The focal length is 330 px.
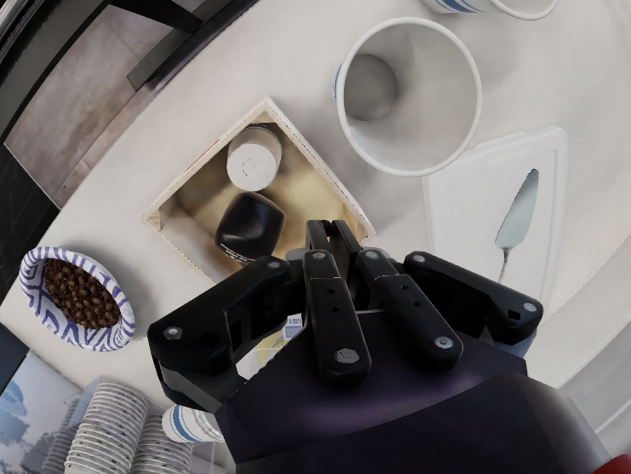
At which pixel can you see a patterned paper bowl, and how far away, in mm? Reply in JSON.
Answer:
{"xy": [31, 262], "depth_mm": 261}

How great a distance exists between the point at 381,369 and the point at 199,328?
1.88 inches

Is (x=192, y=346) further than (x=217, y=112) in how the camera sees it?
No

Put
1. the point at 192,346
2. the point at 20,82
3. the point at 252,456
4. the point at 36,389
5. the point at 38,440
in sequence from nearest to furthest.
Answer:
the point at 252,456, the point at 192,346, the point at 20,82, the point at 38,440, the point at 36,389

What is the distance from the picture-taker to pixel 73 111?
37.13 inches

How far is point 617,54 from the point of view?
0.876 ft

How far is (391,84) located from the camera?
0.258 metres

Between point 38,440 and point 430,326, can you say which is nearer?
point 430,326

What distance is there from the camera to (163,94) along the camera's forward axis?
244 mm

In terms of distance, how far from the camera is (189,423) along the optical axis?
0.359 metres

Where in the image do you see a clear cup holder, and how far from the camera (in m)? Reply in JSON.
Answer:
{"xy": [104, 401], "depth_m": 0.360}

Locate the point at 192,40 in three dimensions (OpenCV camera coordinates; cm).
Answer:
(-39.4, -64.5, 90.9)

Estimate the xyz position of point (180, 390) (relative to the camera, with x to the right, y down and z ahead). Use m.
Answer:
(-0.036, 0.044, 0.081)

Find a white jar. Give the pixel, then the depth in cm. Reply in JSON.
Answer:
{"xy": [261, 164], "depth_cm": 23.4}

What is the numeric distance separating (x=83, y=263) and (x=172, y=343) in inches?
10.62

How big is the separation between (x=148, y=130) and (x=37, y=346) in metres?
0.408

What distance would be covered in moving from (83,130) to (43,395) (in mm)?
1016

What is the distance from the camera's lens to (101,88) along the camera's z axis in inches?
36.48

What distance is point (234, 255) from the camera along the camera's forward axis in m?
0.260

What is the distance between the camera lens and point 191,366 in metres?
0.076
